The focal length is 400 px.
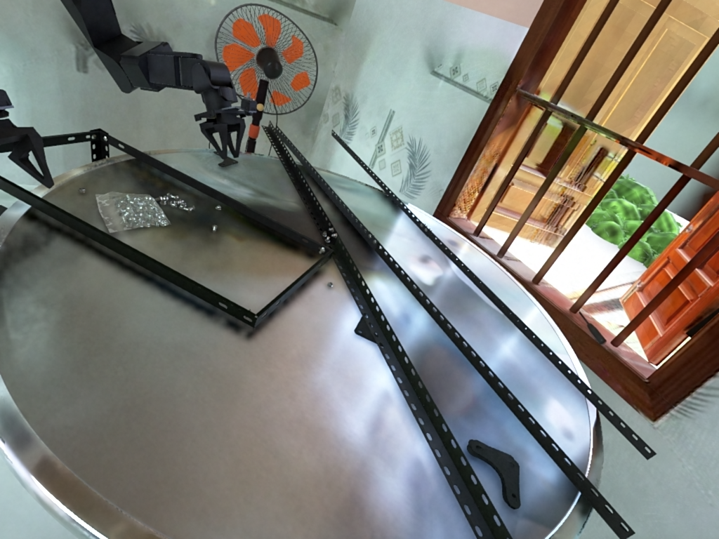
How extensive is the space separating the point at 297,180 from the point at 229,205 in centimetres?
30.0

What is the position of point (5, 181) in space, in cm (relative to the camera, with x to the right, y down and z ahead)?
(-57.5, -14.3, 64.3)

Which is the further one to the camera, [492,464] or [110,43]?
[110,43]

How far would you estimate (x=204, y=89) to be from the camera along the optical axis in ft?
2.84

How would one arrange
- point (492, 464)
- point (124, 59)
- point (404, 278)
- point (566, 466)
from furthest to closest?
point (124, 59) → point (404, 278) → point (566, 466) → point (492, 464)

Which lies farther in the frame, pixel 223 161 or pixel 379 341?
pixel 223 161

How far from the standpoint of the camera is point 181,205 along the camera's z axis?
0.80m

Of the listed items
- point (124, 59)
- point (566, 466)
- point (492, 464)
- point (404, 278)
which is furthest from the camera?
point (124, 59)

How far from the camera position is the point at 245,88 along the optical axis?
1833mm

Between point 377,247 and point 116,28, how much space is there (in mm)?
855

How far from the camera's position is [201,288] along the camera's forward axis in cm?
60.7

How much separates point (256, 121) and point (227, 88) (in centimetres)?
102.4

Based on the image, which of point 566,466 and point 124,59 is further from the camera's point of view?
point 124,59

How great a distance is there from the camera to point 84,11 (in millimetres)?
904

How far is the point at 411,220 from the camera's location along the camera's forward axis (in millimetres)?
1196

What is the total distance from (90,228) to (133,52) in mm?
572

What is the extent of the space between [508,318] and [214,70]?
0.86m

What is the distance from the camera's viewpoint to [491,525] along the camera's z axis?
1.559 feet

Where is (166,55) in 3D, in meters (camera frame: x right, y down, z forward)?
(-0.441, -0.487, 0.900)

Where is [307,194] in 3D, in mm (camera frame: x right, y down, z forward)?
(-139, -204, 1068)

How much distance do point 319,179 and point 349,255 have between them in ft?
1.33

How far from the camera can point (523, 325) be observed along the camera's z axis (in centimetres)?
89.9

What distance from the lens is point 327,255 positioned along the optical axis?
2.668 feet
